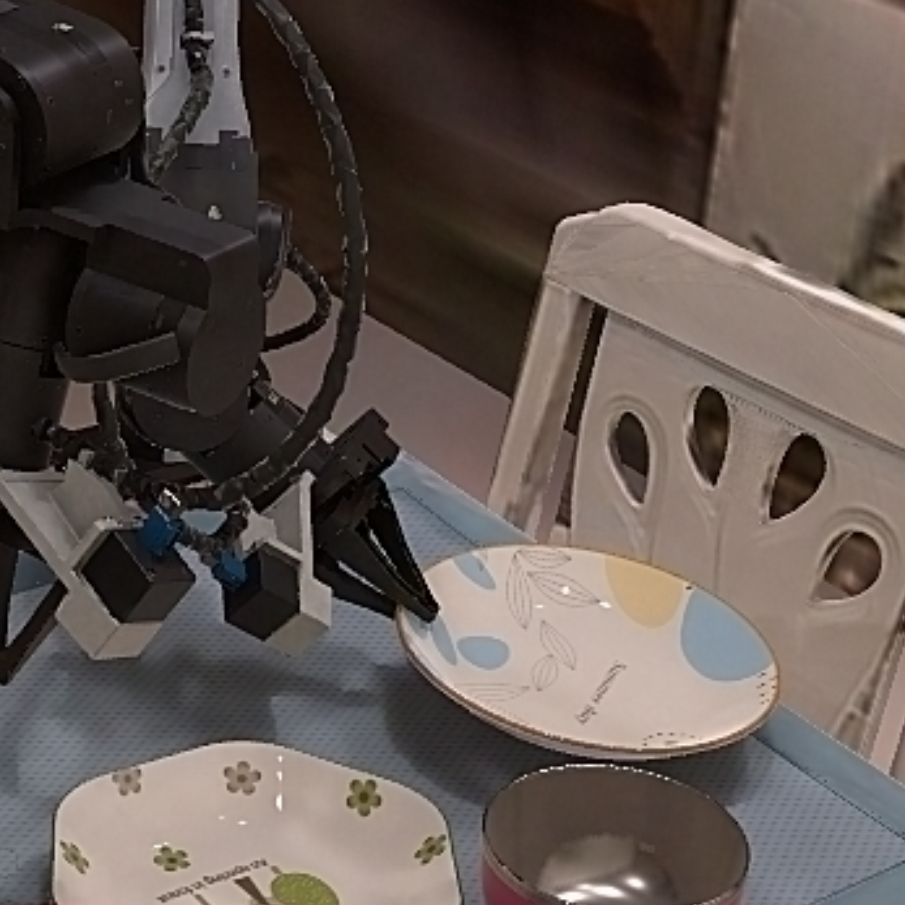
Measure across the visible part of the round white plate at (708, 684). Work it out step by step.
Real size ≈ 19.8 cm
Opposite edges: (396, 614), (779, 690)
Apparent size = √((779 − 396)² + (690 − 614)²) = 390 px
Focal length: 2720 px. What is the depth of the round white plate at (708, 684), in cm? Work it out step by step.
Distance = focal length × real size ÷ apparent size = 2720 × 19.8 ÷ 390 = 138.1 cm
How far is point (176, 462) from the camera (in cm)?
163.1
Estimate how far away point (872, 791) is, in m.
1.373
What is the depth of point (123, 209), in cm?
106.7
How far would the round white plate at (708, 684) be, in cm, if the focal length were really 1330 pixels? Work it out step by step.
Distance = focal length × real size ÷ apparent size = 1330 × 19.8 ÷ 390 = 67.5 cm
